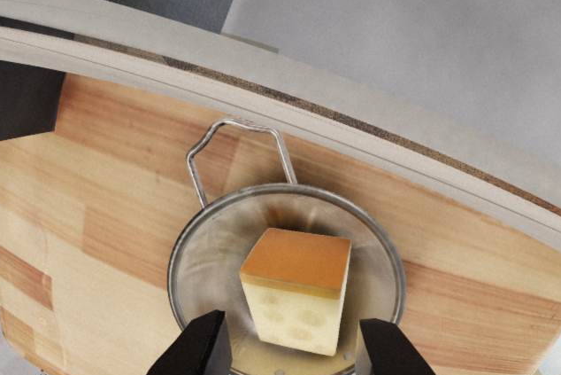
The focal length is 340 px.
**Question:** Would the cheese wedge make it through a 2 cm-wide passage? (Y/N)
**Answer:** N.

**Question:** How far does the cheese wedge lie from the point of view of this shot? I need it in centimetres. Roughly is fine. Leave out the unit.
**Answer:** 12

